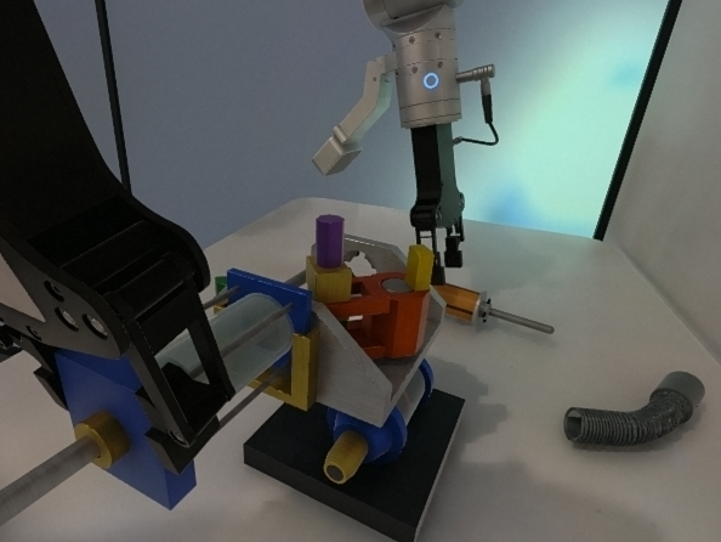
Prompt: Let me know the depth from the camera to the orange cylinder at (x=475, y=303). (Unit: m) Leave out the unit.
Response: 0.424

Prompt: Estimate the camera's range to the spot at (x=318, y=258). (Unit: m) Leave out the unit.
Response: 0.209

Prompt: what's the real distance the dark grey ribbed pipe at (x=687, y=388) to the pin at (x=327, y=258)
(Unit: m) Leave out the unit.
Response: 0.306

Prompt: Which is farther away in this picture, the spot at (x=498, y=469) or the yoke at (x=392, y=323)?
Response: spot at (x=498, y=469)

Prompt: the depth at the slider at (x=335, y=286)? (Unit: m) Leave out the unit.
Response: 0.208

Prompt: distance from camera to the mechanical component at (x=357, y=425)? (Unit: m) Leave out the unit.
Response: 0.226

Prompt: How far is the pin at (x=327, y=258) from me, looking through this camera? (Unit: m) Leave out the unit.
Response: 0.206

